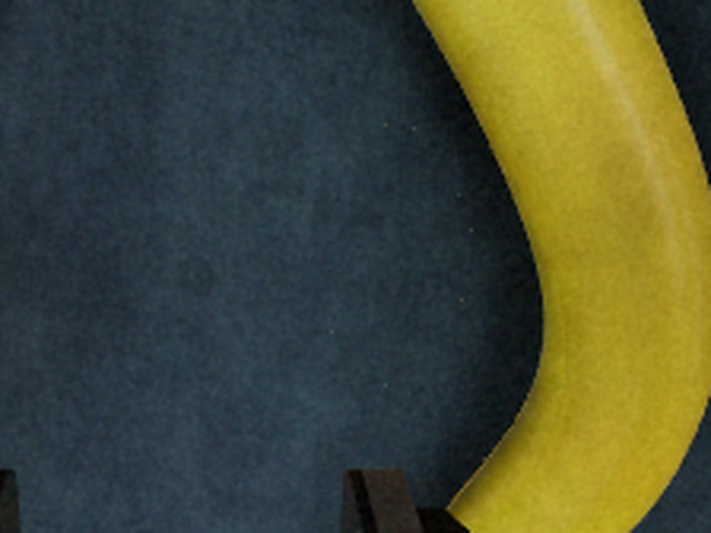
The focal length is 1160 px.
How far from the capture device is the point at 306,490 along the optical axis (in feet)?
0.897

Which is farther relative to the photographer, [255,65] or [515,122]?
[255,65]

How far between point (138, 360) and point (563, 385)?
0.302ft

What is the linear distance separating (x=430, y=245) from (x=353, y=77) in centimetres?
4.1

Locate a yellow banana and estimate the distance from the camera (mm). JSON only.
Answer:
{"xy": [595, 464], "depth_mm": 244}

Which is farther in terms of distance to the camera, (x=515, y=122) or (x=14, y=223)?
(x=14, y=223)

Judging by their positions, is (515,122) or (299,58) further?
(299,58)

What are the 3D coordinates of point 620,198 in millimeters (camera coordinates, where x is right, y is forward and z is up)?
(48, 220, 12)

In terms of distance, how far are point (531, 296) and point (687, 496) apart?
6.7cm

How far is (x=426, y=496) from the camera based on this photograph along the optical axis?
27.8 cm

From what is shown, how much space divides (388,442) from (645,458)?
2.32 inches

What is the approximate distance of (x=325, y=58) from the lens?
23.7cm

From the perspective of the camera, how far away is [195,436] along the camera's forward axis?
265mm

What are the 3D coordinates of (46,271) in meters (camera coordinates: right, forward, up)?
(-0.067, 0.246, -0.001)

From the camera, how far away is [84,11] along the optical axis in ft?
0.747

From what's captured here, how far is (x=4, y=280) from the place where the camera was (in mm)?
245

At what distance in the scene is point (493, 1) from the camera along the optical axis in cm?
20.5

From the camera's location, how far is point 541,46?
20.8cm
